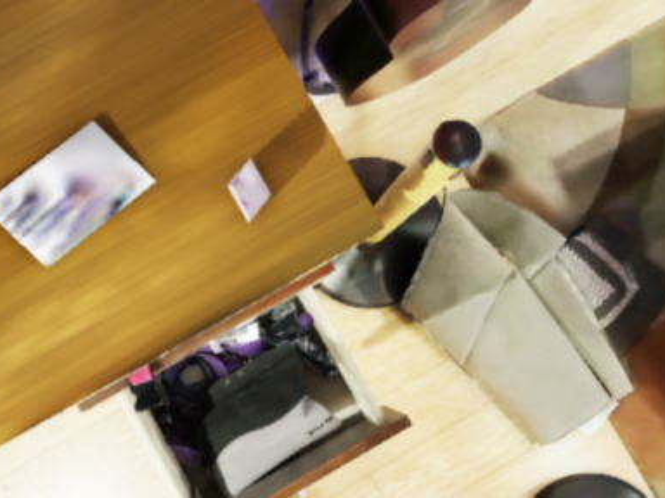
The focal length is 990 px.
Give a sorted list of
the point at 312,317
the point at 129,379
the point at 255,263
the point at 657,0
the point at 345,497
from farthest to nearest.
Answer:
the point at 657,0 → the point at 345,497 → the point at 312,317 → the point at 129,379 → the point at 255,263

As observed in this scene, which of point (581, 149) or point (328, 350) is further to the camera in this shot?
point (581, 149)

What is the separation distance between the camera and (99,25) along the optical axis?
82.1 cm

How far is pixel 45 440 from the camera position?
221.9cm

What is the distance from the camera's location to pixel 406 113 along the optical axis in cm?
235.7

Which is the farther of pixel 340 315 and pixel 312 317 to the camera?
pixel 340 315

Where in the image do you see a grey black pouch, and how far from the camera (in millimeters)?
(246,424), 1397 millimeters

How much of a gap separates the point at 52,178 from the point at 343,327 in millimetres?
1540

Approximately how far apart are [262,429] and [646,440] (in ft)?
4.143

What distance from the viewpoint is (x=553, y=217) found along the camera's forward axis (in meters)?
2.351

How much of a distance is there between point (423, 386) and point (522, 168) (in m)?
0.567

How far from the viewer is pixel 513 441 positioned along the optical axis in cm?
230.0

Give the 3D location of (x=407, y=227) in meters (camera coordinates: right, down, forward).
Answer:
(0.173, -0.050, 2.274)

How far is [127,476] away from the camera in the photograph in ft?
7.298

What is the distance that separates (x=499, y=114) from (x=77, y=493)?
4.314ft

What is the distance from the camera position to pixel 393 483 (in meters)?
2.269

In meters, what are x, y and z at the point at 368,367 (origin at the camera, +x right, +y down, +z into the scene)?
(0.082, 0.275, 2.291)

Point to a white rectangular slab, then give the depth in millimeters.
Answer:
(56,187), 796 millimeters

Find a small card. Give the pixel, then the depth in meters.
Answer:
(250, 182), 0.786 meters

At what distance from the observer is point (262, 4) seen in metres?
1.501
